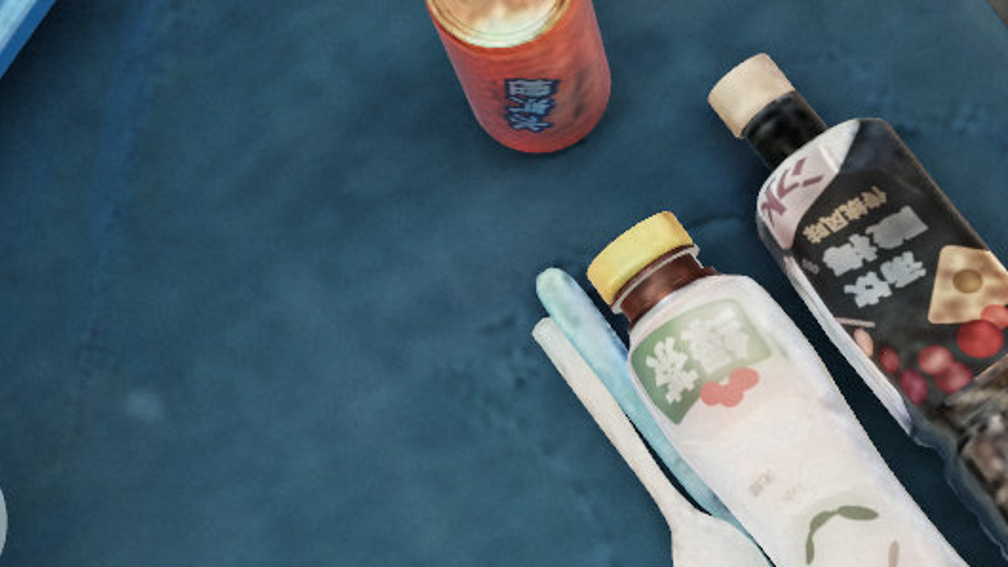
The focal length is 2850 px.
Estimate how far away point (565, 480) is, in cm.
109.2
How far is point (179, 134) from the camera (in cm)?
113.3
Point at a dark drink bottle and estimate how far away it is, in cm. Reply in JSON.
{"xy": [814, 206], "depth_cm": 104.1}
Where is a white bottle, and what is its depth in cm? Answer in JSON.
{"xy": [723, 339], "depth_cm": 103.2}
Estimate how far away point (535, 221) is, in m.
1.112
